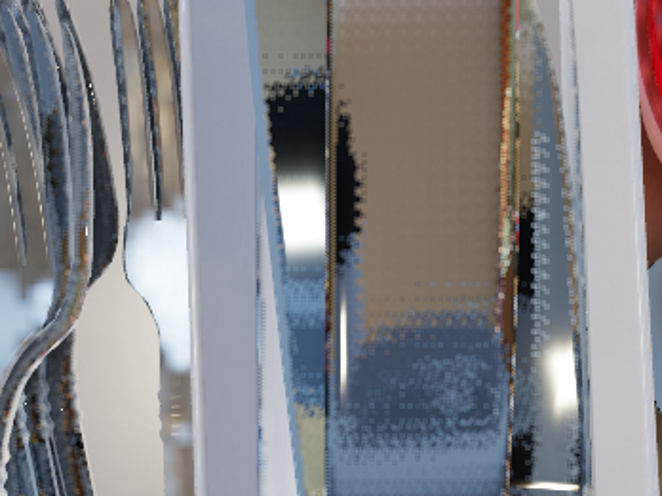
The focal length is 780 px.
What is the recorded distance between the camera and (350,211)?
0.259ft

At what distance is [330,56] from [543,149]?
0.267 feet

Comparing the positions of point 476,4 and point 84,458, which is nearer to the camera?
point 476,4

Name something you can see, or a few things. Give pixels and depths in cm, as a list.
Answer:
- dinner fork (56, 331): 15.6 cm

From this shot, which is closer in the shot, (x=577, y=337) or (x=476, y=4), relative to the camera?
(x=476, y=4)

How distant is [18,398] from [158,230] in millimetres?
41

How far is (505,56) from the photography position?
7.7cm

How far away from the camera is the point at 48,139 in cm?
15.7

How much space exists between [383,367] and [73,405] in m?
0.106

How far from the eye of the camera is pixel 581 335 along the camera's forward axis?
0.473ft

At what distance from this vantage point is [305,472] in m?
0.150

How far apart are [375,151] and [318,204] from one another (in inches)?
2.70

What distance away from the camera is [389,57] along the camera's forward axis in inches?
3.12

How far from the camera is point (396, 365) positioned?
3.05 inches

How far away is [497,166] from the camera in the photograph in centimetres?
7.7

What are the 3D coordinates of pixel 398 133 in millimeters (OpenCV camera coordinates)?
(7, -12, 79)

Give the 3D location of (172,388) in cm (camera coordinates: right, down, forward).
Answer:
(-3.0, 2.7, 15.6)

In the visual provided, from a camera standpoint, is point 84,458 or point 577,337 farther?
point 84,458
